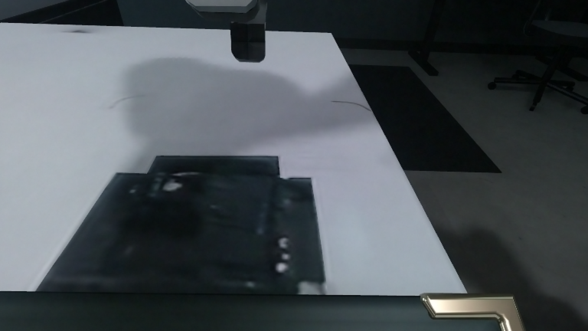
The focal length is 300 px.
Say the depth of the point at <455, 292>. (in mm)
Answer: About 165 mm.
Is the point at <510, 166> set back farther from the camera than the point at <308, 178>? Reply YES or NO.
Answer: YES.
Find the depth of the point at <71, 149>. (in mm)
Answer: About 256 mm.
